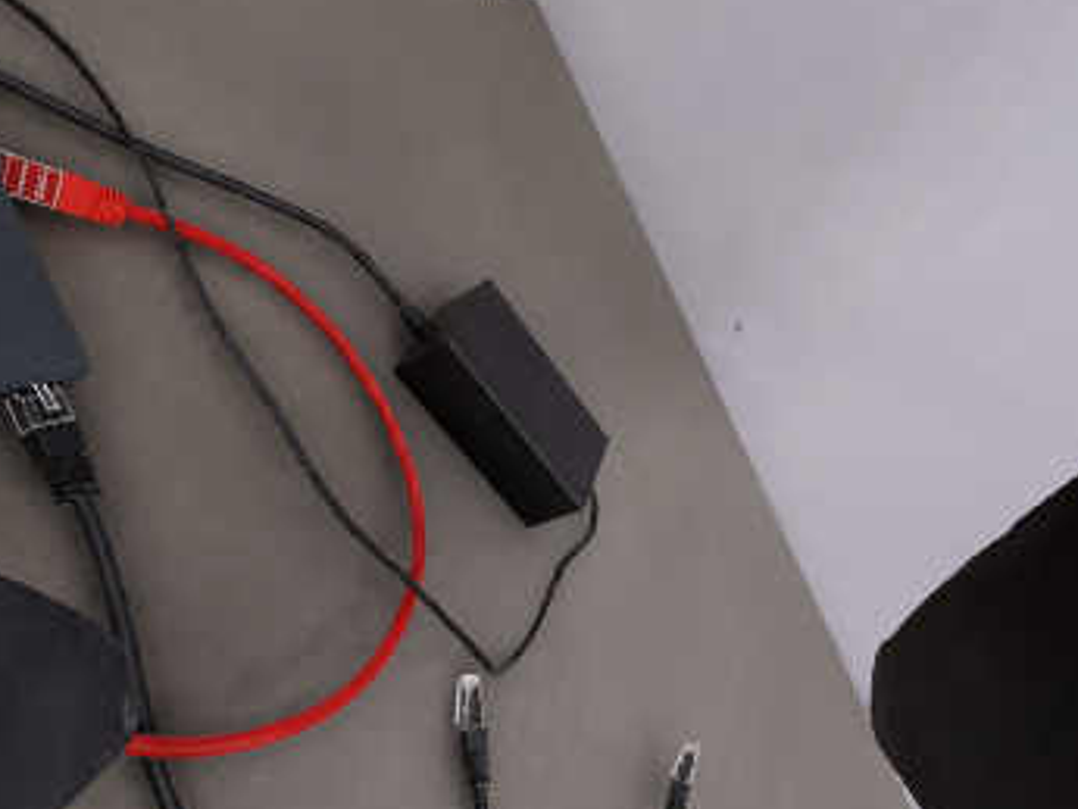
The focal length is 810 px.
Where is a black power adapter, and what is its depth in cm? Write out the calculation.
Pixel: (532, 470)
Edge pixels: (434, 314), (580, 511)
Size in pixels = √((580 - 434)² + (511 - 314)²) = 245 px
Physical size ≈ 11.7 cm
Depth = focal length · physical size / size in pixels = 810 · 11.7 / 245 = 38.7 cm
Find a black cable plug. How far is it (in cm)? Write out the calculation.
Pixel: (45, 404)
Edge pixels: (33, 387), (75, 499)
Size in pixels = √((75 - 33)² + (499 - 387)²) = 120 px
Physical size ≈ 3.3 cm
Depth = focal length · physical size / size in pixels = 810 · 3.3 / 120 = 22.3 cm
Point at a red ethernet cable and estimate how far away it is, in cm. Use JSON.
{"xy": [207, 744], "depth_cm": 22.8}
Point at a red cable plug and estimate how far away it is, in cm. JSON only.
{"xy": [64, 192], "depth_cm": 25.5}
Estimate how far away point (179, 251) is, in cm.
28.6
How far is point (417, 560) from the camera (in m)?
0.316
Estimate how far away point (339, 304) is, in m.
0.356
